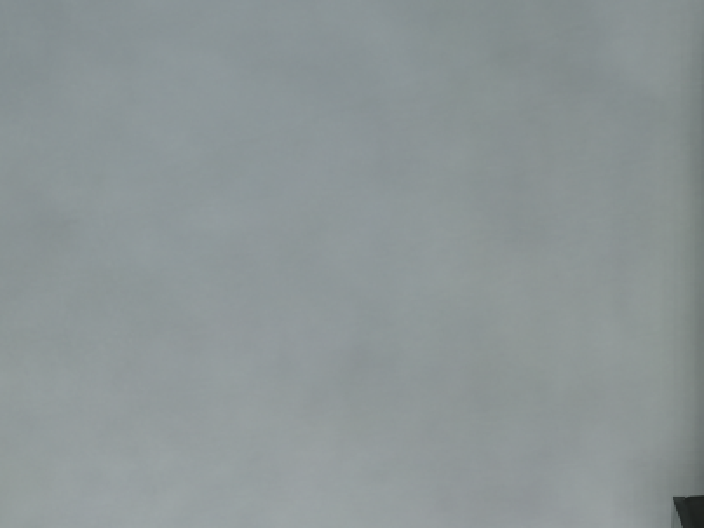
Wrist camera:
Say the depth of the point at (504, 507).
Around 19.1cm.
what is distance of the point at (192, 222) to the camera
The depth is 18.8cm.
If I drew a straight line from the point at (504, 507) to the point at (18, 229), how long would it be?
My estimate is 7.7cm.
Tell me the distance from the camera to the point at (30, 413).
The depth is 19.6cm.
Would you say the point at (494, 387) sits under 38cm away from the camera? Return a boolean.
True
